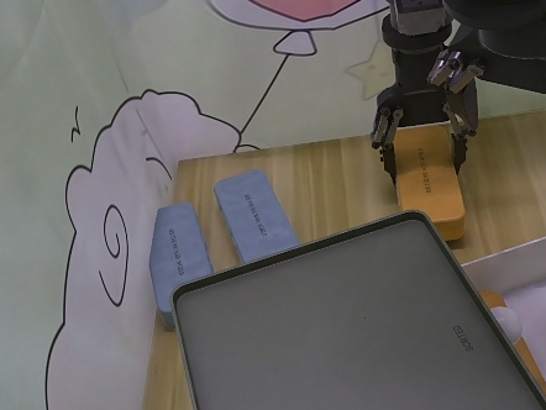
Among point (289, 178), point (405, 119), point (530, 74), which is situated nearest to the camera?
point (530, 74)

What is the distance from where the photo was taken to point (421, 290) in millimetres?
477

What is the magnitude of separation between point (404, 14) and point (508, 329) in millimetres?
297

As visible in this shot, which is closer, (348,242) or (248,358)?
(248,358)

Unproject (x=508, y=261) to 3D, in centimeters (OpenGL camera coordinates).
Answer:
(20.1, -4.8, -59.0)

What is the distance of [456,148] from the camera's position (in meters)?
0.774

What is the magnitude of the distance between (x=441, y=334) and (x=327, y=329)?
0.075 meters

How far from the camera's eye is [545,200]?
31.12 inches

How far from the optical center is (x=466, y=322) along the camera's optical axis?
1.481 ft

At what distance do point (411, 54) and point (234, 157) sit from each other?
1.067 ft

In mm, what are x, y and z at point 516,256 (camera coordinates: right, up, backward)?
(208, -44, -589)

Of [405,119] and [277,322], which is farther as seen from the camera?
[405,119]

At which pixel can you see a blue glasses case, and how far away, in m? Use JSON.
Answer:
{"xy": [250, 192], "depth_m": 0.838}

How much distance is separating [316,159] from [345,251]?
40.8cm

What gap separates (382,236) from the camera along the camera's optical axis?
51.9cm

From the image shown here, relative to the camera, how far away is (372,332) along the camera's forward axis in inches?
18.05

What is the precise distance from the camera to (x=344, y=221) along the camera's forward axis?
82.2 cm

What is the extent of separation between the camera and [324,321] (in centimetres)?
47.2
